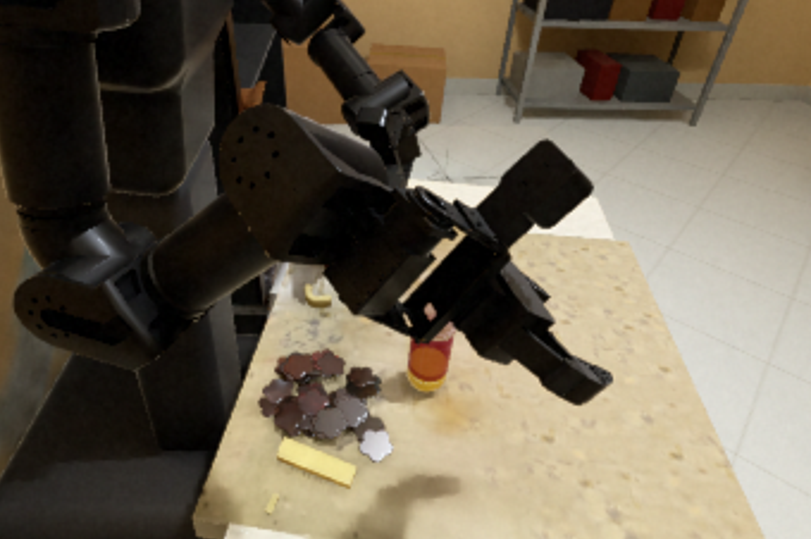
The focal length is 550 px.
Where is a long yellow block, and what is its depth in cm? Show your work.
Pixel: (327, 471)
Edge pixels: (279, 447), (352, 477)
Apparent span = √((352 − 279)² + (477 − 447)²) = 79 px
Actual span ≈ 9.4 cm
Distance from the camera = focal length × actual span ÷ apparent span = 550 × 9.4 ÷ 79 = 65.4 cm
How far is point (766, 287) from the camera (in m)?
1.909
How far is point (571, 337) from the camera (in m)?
0.839
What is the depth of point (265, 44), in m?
1.710
